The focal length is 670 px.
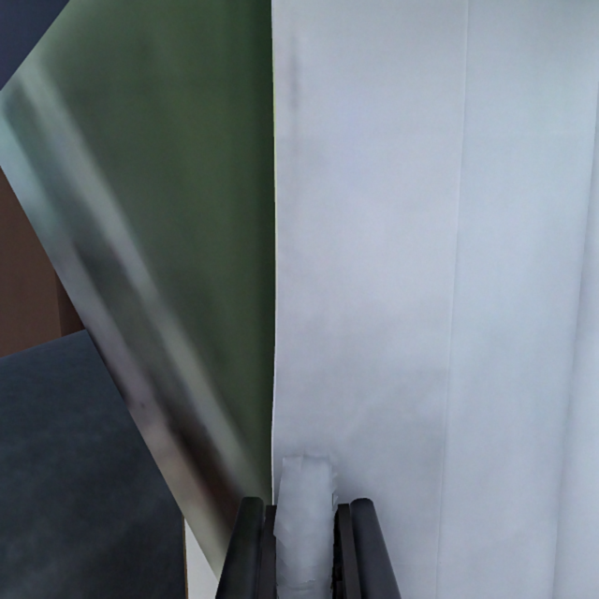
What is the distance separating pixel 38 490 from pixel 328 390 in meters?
0.204

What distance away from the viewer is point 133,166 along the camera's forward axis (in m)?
0.182

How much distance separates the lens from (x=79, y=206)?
19.6 centimetres

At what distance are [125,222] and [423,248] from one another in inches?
4.30

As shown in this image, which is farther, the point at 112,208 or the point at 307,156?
the point at 112,208

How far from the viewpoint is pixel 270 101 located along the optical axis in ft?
0.511

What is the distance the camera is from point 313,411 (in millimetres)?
110

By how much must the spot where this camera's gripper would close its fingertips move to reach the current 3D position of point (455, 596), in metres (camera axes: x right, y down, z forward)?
(0.027, 0.008, 0.005)

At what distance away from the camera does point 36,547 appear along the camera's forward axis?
258 millimetres

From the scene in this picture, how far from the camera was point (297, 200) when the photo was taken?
101mm

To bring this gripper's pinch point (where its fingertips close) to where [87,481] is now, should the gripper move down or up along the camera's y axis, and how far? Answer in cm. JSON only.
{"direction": "down", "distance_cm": 3.1}

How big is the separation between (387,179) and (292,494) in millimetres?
51

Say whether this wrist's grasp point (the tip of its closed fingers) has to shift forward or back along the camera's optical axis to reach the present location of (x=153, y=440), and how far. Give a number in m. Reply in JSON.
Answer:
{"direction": "forward", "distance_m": 0.084}

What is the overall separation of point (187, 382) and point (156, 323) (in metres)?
0.019

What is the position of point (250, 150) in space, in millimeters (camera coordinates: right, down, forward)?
(-12, -36, 162)

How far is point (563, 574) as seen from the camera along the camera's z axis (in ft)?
0.448

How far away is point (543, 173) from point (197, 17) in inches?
3.71

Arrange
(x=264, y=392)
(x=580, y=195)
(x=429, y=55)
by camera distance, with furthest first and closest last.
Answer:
(x=264, y=392), (x=580, y=195), (x=429, y=55)

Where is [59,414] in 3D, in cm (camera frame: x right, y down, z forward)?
(-10.8, 5.1, 30.1)

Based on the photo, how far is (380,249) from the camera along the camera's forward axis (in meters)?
0.104

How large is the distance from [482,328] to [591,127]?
3.9cm

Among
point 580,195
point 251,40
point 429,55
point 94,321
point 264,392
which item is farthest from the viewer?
point 94,321

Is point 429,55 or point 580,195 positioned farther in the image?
point 580,195

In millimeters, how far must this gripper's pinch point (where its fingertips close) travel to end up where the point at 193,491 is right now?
88

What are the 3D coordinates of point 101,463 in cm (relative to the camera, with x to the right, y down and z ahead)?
(-8.7, 7.2, 29.5)

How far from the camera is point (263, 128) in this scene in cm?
15.8

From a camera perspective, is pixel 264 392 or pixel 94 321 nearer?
pixel 264 392
